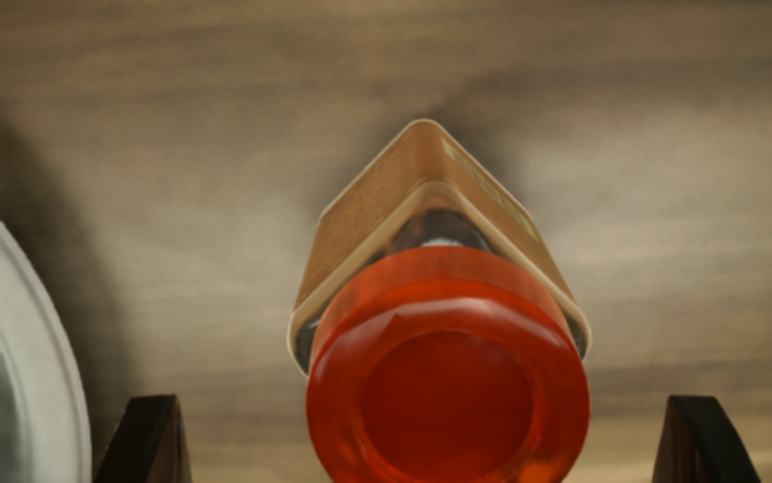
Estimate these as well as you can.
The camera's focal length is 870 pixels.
Input: The spot at (374, 199): how far above or below the gripper axis, as the wrist camera sees it, in cm? Return JSON. Use signs: + is up.
Output: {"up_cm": 1.1}
Input: What's the distance from the claw tips to the spot at (285, 35), in cm? Return JSON.
Output: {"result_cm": 11.3}
Input: Find: distance between gripper tips and the spot at (152, 76). (in cm) Return JSON.
Output: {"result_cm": 12.3}
Input: sideways move needed to align with the spot at (374, 199), in cm? Return JSON. Use signs: + is right.
Output: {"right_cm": -0.8}
Input: How far forward until the jaws are level with the spot at (374, 199), in cm? Return JSON.
Output: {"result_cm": 5.2}
